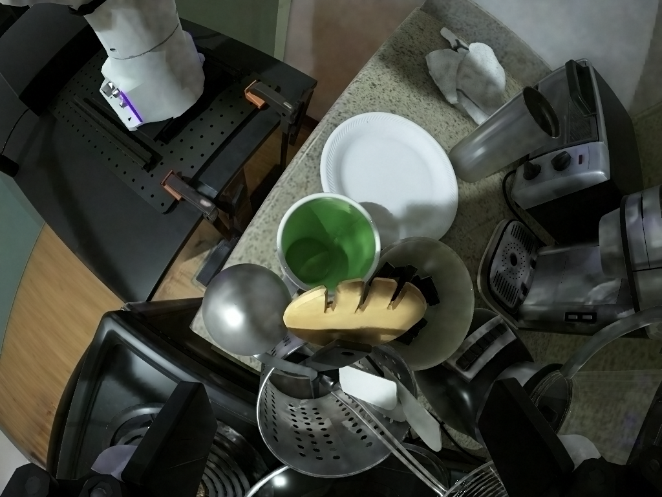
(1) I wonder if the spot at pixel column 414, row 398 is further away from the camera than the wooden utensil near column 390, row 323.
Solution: Yep
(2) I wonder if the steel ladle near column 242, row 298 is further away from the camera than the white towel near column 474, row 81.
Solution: Nope
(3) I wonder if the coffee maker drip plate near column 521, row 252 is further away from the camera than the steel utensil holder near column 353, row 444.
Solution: Yep
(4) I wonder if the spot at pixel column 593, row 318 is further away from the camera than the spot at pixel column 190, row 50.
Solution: Nope
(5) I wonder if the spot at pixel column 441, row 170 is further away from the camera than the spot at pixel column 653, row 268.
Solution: Yep
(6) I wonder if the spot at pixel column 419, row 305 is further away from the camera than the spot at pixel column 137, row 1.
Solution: Nope
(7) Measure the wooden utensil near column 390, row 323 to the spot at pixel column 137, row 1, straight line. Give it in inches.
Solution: 14.9 in
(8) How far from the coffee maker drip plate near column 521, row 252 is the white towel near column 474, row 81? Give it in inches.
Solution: 13.7 in
